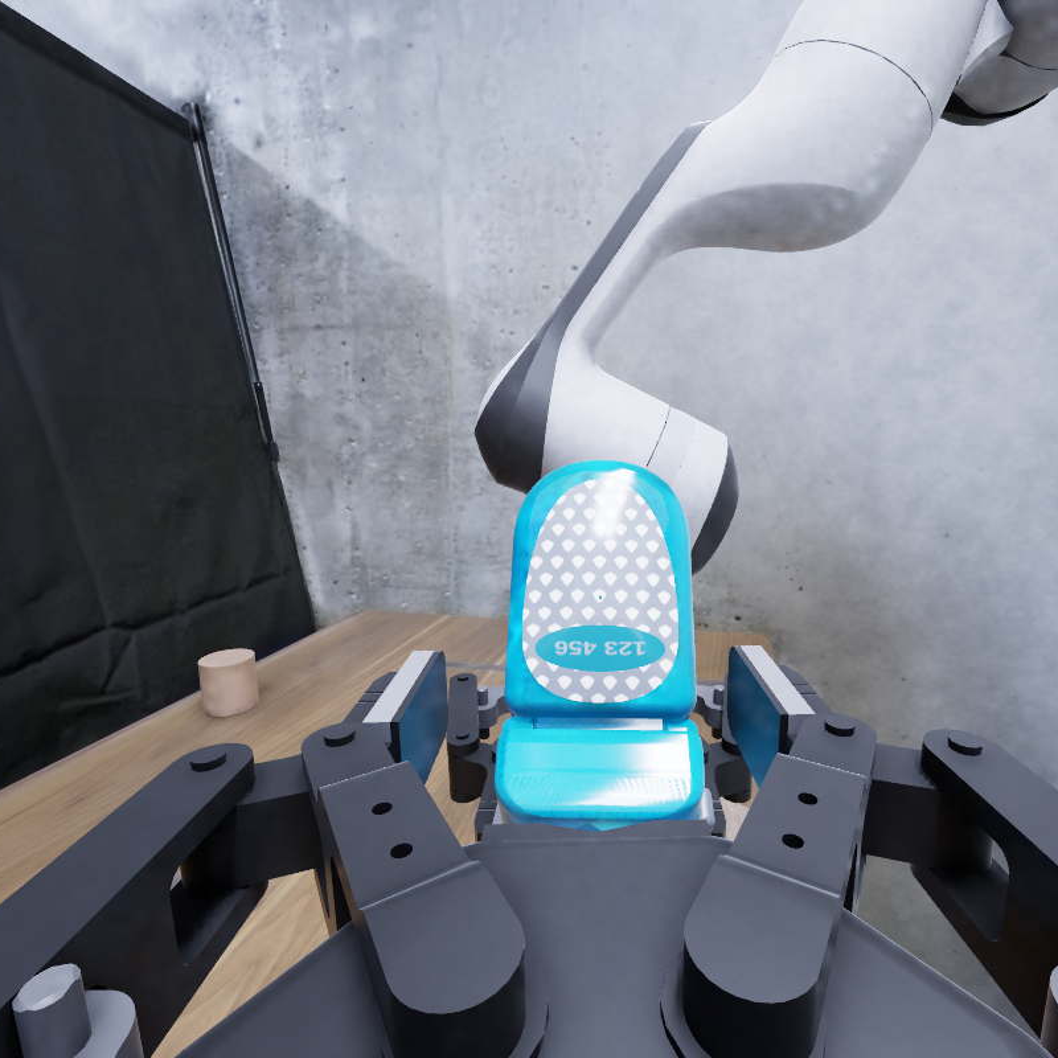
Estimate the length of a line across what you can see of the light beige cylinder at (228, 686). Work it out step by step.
True size ≈ 7.8 cm
Endpoints: (225, 650), (231, 715)
Size in the image = sqrt((231 - 225)^2 + (715 - 650)^2) = 65 px
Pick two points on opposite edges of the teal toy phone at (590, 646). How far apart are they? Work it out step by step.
True size ≈ 4.9 cm
Endpoints: (506, 646), (694, 646)
Size in the image = 694 - 506 = 188 px
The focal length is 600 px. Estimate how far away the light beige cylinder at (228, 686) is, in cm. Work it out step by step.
Depth = focal length * true size / size in the image = 600 * 7.8 / 65 = 72.0 cm
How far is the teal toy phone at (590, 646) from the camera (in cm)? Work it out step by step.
Depth = focal length * true size / size in the image = 600 * 4.9 / 188 = 15.6 cm
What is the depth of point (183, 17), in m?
1.050
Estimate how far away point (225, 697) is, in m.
0.698
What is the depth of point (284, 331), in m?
1.100
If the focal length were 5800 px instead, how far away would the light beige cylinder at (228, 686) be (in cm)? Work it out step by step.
Depth = focal length * true size / size in the image = 5800 * 7.8 / 65 = 696.0 cm
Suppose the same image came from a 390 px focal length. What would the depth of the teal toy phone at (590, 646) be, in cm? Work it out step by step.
Depth = focal length * true size / size in the image = 390 * 4.9 / 188 = 10.2 cm
